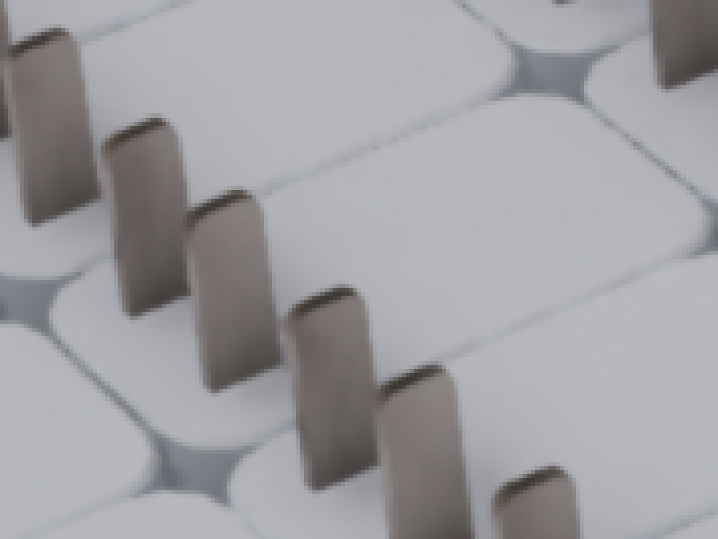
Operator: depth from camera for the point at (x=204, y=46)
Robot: 58cm
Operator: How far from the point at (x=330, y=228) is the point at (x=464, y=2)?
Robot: 3cm
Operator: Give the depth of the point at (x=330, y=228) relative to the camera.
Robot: 55cm
